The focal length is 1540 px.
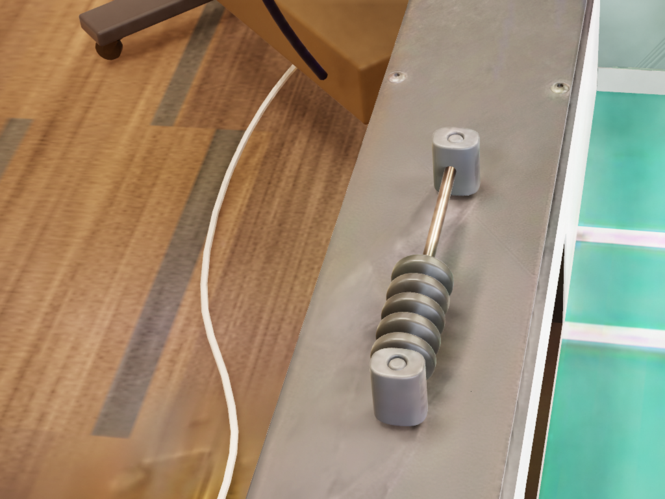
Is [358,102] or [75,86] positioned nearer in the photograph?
[358,102]

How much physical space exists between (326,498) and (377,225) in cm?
18.6

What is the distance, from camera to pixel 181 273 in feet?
6.891

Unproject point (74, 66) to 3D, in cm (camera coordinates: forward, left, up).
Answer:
(249.8, 41.8, 29.6)

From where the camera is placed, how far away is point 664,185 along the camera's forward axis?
3.282ft

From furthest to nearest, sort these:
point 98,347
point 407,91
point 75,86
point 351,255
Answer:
point 75,86 > point 98,347 > point 407,91 > point 351,255

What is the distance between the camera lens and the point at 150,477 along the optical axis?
183.4cm

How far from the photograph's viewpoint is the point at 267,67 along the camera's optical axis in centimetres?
244.9

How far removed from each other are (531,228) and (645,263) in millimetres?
165

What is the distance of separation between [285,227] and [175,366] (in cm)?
29.1

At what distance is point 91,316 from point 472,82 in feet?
4.019

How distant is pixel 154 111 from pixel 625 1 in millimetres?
1433

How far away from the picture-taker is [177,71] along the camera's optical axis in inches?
96.93

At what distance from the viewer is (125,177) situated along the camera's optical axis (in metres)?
2.270

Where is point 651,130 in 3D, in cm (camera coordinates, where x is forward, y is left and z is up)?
(104.5, -21.6, 8.1)

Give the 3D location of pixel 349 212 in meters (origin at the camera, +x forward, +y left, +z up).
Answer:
(0.831, -0.009, 0.020)

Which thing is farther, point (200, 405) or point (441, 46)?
point (200, 405)

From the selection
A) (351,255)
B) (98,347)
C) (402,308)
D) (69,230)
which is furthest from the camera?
(69,230)

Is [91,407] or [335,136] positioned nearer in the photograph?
[91,407]

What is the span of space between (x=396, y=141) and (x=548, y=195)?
98 mm

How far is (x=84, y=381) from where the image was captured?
1.963 meters

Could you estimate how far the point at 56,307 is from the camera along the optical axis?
6.793 feet

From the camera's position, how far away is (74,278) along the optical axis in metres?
2.112
